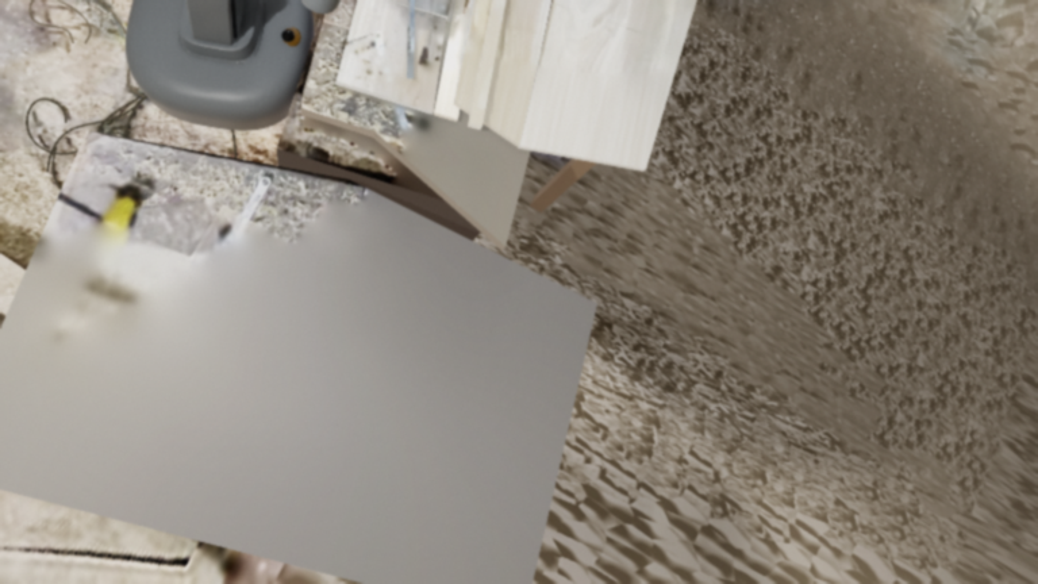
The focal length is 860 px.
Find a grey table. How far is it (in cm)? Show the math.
Pixel: (130, 330)
Opposite edges: (15, 293), (566, 435)
Span in the image = sqrt((566 - 15)^2 + (435 - 293)^2) = 569 px
Actual span ≈ 141.3 cm
Depth = focal length * actual span / span in the image = 860 * 141.3 / 569 = 213.6 cm
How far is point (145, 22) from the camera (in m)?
2.700
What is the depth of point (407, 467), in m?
2.221
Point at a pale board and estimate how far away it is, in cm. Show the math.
Pixel: (614, 108)
Opposite edges: (539, 58), (670, 88)
Span in the image = sqrt((670 - 539)^2 + (88 - 58)^2) = 134 px
Actual span ≈ 39.1 cm
Depth = focal length * actual span / span in the image = 860 * 39.1 / 134 = 250.9 cm
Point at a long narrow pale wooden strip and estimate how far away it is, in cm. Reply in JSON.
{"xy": [484, 89], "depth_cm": 230.3}
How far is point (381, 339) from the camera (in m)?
2.256
